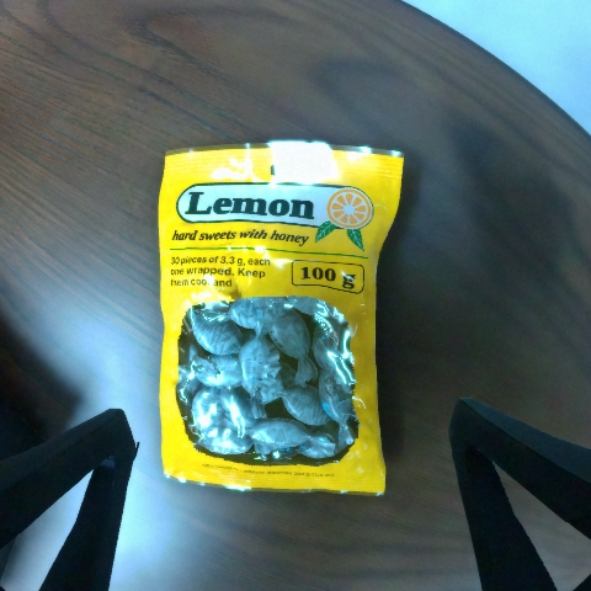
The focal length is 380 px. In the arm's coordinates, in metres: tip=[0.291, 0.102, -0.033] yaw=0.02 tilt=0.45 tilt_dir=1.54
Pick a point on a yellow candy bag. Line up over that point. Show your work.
Yellow candy bag: pixel (305, 285)
Going straight down, the gripper lands at: (286, 380)
Gap right in the picture ≈ 0.009 m
Gap up in the picture ≈ 0.040 m
Picture right, in the arm's axes = (cos(yaw), sin(yaw)) = (cos(0.02), sin(0.02)) = (1.000, 0.020)
Picture up, in the arm's axes = (-sin(yaw), cos(yaw)) = (-0.020, 1.000)
Move = gap right × picture right + gap up × picture up = 0.009 × (1.000, 0.020) + 0.040 × (-0.020, 1.000) = (0.008, 0.040) m
New position = tip + move = (0.291, 0.102) + (0.008, 0.040) = (0.299, 0.142) m
Distance to move = √(0.008² + 0.040²) = 0.041 m
Lined up to begin with (within 0.02 m)? 0.041 ≥ 0.02, so no
